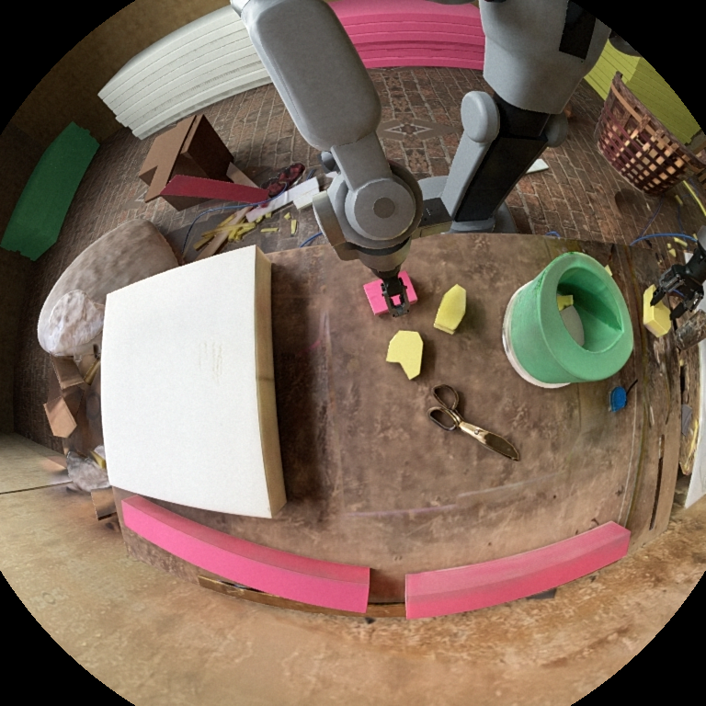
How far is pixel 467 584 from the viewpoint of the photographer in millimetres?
407

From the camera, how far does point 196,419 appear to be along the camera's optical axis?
50.9 cm

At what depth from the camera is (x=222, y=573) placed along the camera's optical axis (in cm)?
47.7

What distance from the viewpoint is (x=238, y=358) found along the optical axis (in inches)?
20.17

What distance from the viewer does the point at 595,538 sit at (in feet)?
1.288

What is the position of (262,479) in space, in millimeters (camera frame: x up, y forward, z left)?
(-234, 476, 168)

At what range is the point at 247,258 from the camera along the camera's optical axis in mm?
542

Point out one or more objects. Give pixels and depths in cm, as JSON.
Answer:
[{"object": "long pink foam bar", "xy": [275, 563], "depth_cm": 47.7}, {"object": "green hollow cylinder", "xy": [537, 357], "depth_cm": 41.1}, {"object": "yellow foam scrap", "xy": [656, 322], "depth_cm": 32.4}, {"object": "scissors", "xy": [489, 441], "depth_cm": 50.2}, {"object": "pink foam strip", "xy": [433, 602], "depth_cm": 39.8}, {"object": "white foam block", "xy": [200, 428], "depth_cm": 50.5}]

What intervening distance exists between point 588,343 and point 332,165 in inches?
22.73

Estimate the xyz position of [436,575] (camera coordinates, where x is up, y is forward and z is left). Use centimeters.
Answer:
(-47.7, 46.3, -17.8)

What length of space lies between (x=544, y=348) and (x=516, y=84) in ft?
1.779

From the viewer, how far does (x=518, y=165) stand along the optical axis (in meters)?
0.603

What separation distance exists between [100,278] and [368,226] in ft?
5.640

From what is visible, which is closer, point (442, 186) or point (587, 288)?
point (587, 288)

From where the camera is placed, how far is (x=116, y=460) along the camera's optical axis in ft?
1.740

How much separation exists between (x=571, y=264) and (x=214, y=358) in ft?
2.255

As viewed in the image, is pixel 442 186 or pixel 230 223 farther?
pixel 230 223

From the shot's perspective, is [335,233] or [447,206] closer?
[335,233]
